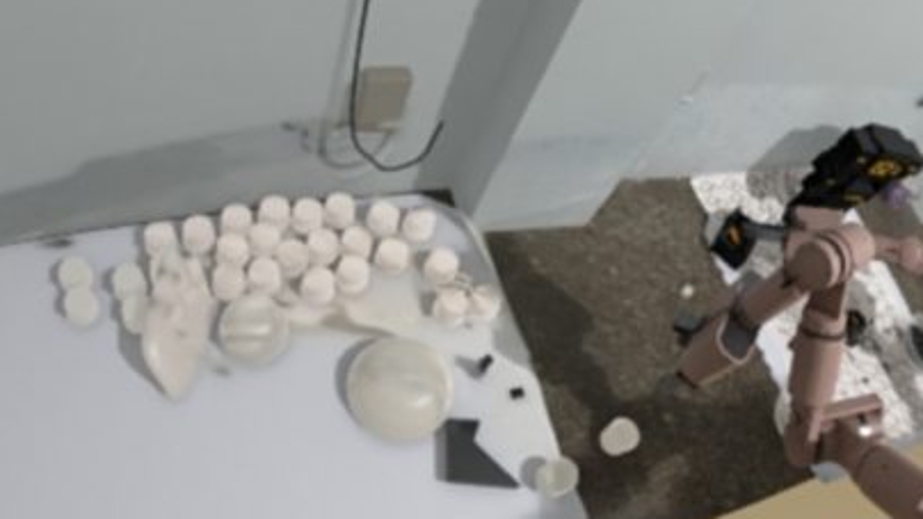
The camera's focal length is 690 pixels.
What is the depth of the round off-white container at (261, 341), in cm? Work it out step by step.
Actual size ≈ 9.9 cm
Opposite edges: (253, 293), (253, 362)
Size in the image = 362 − 293 = 69 px
Depth = focal length × actual size / size in the image = 690 × 9.9 / 69 = 99.0 cm
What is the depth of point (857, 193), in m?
1.237
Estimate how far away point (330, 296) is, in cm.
103.9
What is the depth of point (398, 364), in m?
0.958
